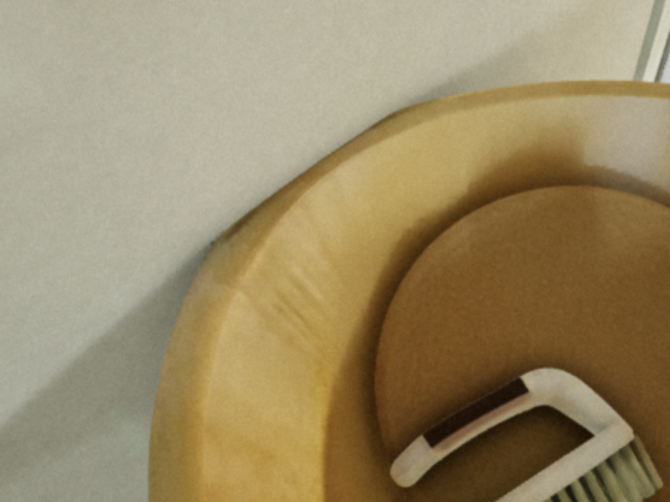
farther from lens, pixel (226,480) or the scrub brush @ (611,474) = the scrub brush @ (611,474)
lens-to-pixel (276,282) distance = 22 cm
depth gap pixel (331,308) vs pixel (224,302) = 5 cm
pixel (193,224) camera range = 21 cm
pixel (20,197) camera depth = 16 cm
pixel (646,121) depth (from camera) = 26 cm
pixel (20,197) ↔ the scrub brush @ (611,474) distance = 22 cm
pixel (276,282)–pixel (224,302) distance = 3 cm
